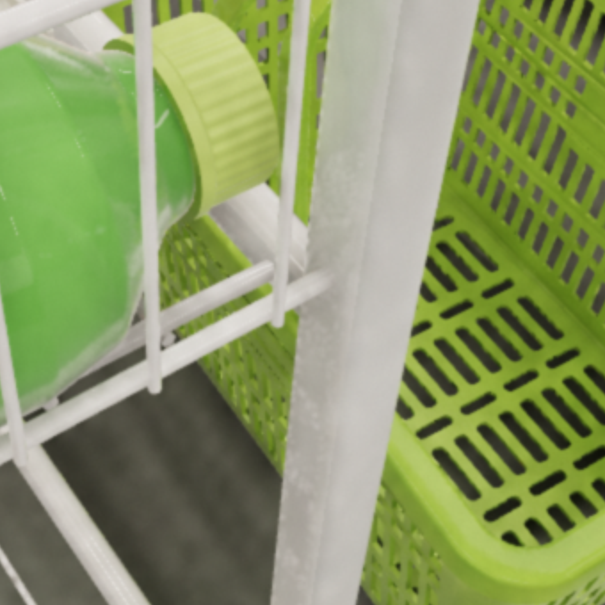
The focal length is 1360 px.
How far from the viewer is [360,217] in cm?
20.6

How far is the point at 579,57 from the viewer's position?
65.7 cm

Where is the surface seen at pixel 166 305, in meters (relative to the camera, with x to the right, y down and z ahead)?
(-0.069, 0.001, 0.685)

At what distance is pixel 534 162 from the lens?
0.709 meters

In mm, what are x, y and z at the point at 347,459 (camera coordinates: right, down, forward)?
(8, 30, 259)

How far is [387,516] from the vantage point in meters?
0.527

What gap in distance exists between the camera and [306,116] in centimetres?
41.7

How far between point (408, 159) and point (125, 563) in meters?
0.457

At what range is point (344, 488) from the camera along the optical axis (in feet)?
0.876

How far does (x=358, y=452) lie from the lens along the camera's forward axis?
0.259m

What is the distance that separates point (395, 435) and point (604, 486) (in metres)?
0.243

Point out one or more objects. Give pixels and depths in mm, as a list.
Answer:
- wire rack [390,45]: 179 mm
- green basket [474,586]: 436 mm

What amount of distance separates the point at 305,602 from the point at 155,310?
13.2 centimetres

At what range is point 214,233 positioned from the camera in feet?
1.668
